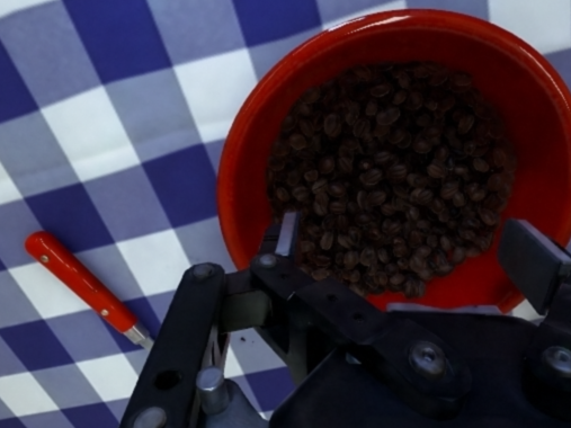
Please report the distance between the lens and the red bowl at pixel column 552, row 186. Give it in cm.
15.8 cm
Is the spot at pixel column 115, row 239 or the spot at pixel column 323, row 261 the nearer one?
The spot at pixel column 323, row 261
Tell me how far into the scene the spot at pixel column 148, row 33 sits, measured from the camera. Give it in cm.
19.4 cm
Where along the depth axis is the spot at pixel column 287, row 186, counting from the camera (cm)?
20.3 cm
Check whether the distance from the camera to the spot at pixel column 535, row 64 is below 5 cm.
Nope
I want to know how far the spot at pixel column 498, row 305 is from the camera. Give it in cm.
17.7 cm
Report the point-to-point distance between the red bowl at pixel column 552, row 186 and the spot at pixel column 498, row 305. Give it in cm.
6.4 cm
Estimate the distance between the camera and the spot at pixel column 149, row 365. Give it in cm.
7.9 cm
